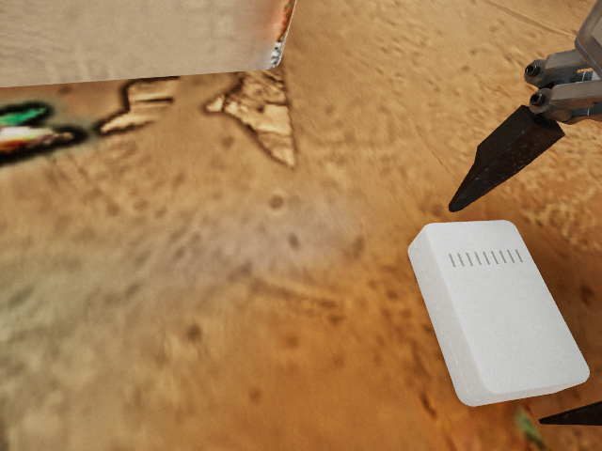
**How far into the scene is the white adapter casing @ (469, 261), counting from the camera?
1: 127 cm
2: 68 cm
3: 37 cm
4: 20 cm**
4

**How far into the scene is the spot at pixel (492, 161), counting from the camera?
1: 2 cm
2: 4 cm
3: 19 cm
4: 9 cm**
3

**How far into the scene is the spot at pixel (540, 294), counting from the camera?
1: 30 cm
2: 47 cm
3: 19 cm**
3

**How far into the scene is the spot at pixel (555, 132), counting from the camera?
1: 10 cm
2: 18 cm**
2

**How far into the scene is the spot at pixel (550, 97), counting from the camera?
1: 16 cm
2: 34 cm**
1

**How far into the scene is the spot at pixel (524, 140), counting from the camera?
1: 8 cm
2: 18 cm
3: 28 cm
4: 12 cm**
2

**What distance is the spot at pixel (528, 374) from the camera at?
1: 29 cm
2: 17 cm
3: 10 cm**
2

